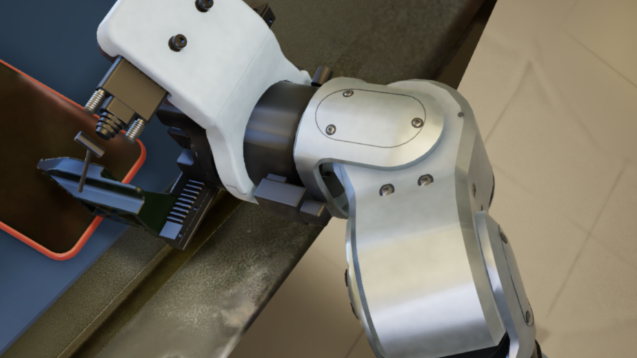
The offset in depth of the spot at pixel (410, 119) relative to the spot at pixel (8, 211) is -10.5 cm.
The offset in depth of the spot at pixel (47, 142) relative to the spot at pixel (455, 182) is 13.6 cm.
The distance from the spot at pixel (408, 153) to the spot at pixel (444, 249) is 4.4 cm.
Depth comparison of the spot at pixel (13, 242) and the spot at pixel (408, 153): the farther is the spot at pixel (13, 242).
